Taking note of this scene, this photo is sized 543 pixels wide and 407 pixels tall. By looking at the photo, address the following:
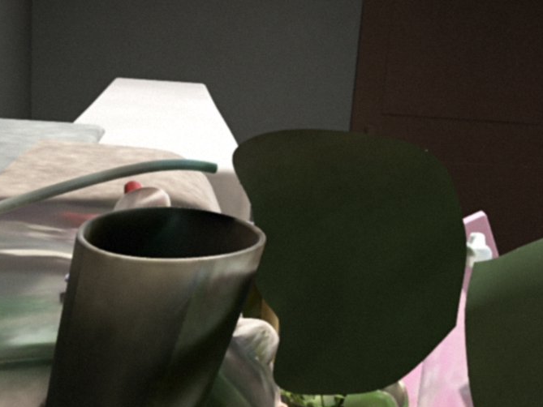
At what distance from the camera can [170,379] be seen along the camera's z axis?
19.0cm

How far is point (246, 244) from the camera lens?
220 millimetres

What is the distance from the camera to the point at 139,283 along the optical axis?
18.4 cm

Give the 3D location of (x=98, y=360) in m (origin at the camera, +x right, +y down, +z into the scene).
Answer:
(-0.043, 0.039, 0.189)

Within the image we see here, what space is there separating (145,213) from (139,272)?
0.055m

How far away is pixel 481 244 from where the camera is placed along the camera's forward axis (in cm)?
62.1

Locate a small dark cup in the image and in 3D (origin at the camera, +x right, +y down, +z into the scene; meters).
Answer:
[196, 286], at (-0.018, 0.020, 0.185)

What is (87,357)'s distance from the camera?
0.626 ft

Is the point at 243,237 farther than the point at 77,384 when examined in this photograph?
Yes

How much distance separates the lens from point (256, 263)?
0.200m

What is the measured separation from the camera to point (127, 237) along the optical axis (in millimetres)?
232

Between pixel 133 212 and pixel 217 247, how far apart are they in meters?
0.028

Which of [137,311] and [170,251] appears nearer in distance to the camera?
[137,311]

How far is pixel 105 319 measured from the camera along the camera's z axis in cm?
18.8

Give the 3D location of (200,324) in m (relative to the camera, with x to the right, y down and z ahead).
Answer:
(-0.018, 0.030, 0.189)
